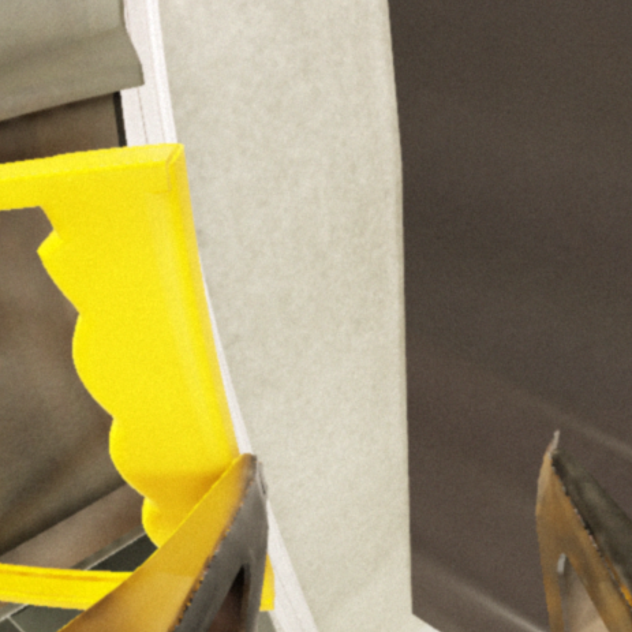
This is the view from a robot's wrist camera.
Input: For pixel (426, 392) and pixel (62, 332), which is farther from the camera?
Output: pixel (426, 392)
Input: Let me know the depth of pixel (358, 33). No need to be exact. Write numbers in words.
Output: fifty-four centimetres
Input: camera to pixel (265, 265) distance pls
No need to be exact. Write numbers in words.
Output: fifty-eight centimetres
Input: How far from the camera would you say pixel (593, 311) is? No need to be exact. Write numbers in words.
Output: fifty-one centimetres
